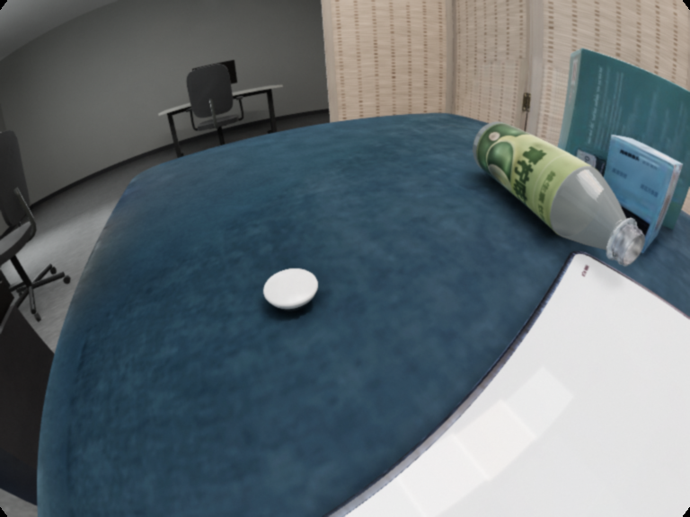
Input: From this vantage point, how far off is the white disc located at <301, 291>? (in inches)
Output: 5.6
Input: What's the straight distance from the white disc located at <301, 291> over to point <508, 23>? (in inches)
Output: 36.5
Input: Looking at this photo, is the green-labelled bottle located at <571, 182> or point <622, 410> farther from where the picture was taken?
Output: green-labelled bottle located at <571, 182>
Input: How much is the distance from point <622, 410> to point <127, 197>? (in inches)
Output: 20.1
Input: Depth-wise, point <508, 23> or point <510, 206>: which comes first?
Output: point <510, 206>
